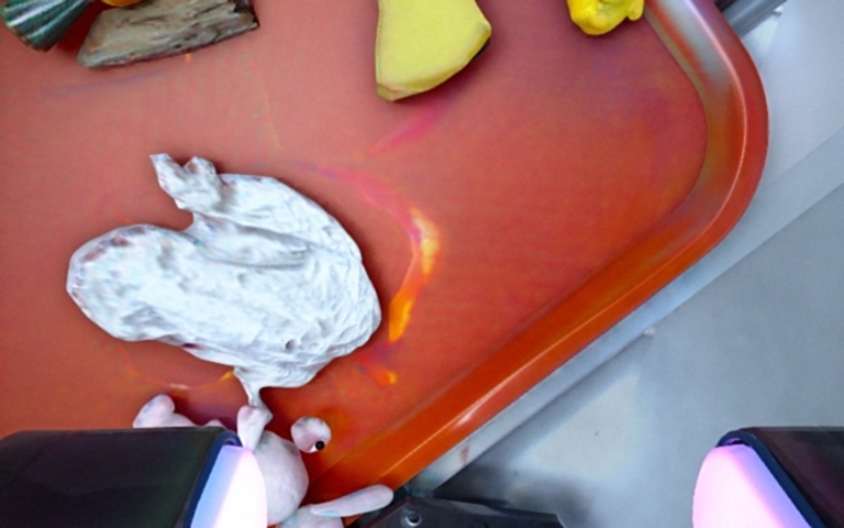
[INFO] pixel (13, 153) approach depth from the gripper tips: 8.0 inches
[INFO] planar end effector move to pixel (488, 183): 0.8 inches to the right and 0.1 inches up
[INFO] pixel (488, 183) distance to camera: 11.5 inches
[INFO] pixel (312, 213) L/R of the fingertips: left
[INFO] pixel (13, 153) sideways distance from gripper: 6.7 inches to the left
[INFO] pixel (312, 213) depth along approach from fingertips: 7.3 inches
